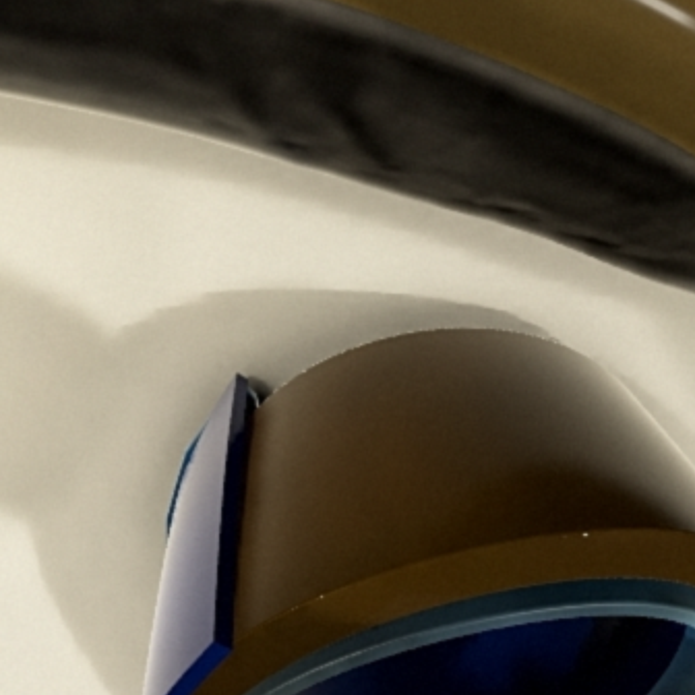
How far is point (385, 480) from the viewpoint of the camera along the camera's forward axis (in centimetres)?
7.1

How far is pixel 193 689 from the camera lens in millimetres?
64

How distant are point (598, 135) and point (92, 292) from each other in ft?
0.26

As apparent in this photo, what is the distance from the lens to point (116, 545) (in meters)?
0.12

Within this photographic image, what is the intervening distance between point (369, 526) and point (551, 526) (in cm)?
1.8

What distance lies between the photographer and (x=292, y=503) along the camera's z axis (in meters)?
0.07

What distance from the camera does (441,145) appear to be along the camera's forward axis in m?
0.06

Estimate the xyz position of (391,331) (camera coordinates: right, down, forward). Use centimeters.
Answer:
(0.7, -0.3, 10.9)

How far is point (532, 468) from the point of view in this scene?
0.225 ft

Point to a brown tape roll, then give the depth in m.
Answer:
(400, 480), 0.070 m

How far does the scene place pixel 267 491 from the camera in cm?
8.0

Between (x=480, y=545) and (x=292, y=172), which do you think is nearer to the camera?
(x=480, y=545)

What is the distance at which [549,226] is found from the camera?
0.212 ft

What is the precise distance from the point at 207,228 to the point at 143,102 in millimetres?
45

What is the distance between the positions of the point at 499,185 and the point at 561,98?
1.1 centimetres

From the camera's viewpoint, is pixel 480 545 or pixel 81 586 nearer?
pixel 480 545

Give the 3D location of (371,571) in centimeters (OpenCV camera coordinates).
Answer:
(0.3, 2.1, 6.0)
